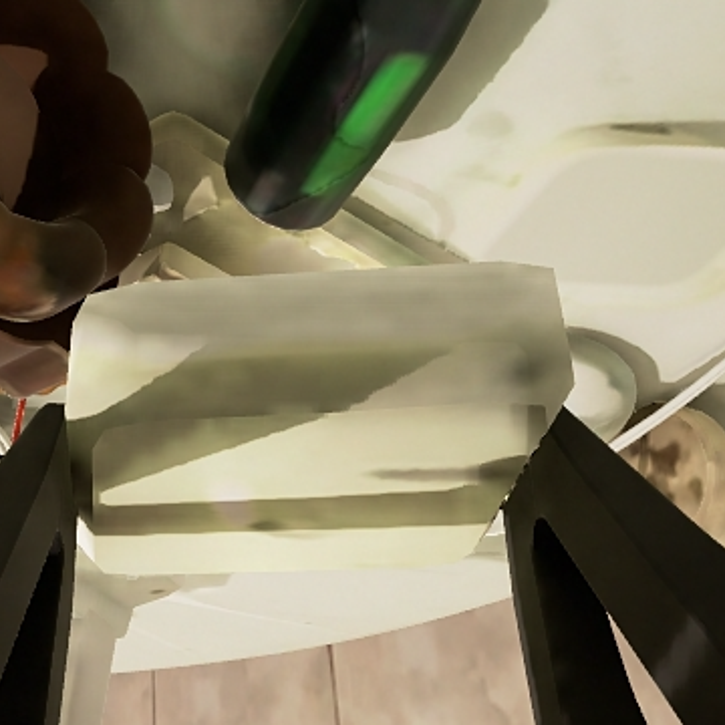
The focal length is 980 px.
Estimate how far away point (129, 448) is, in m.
0.099
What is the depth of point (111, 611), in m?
0.479
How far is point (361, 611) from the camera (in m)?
0.602
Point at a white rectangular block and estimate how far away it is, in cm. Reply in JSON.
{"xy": [369, 440], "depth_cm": 9.8}
